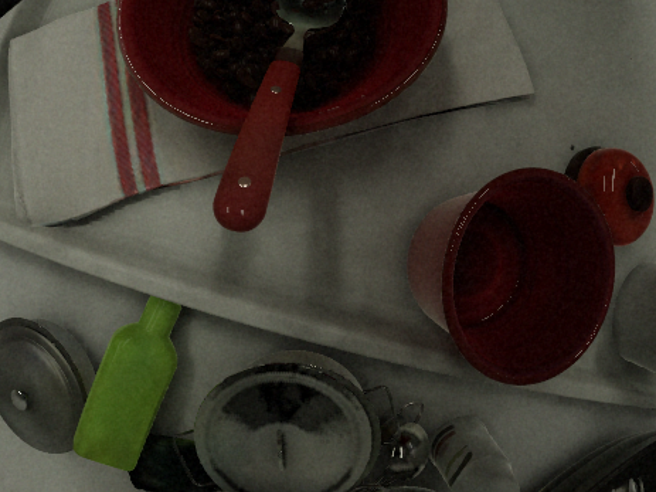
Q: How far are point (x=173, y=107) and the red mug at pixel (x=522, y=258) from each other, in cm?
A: Approx. 21.3 centimeters
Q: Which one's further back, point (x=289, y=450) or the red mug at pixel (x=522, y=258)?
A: The red mug at pixel (x=522, y=258)
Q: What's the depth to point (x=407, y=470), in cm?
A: Approx. 20.2 centimeters
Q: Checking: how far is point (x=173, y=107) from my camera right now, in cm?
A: Approx. 15.1 centimeters
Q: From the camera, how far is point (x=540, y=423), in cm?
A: Approx. 23.3 centimeters
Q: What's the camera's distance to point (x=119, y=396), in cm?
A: Approx. 18.1 centimeters
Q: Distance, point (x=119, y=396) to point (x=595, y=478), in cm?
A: Approx. 31.6 centimeters
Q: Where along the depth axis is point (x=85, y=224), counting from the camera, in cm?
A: Approx. 20.7 centimeters
